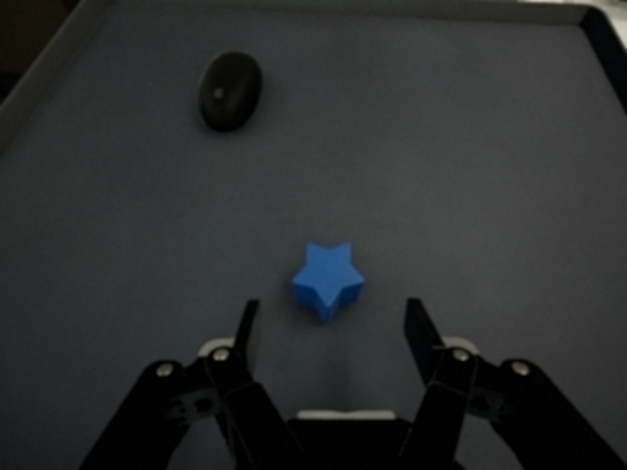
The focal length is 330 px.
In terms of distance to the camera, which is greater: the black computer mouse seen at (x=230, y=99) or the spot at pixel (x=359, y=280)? Probably the black computer mouse seen at (x=230, y=99).
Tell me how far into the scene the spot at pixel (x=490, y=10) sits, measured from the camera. I'd estimate 0.390 m.
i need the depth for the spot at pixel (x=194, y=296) Roughly 0.236 m.
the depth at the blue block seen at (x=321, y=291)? 0.194 m, roughly.
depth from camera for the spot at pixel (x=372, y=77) Estimated at 0.350 m.
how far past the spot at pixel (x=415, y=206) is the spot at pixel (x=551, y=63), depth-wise It's 0.088 m farther away.
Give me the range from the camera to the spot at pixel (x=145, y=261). It's about 0.249 m away.
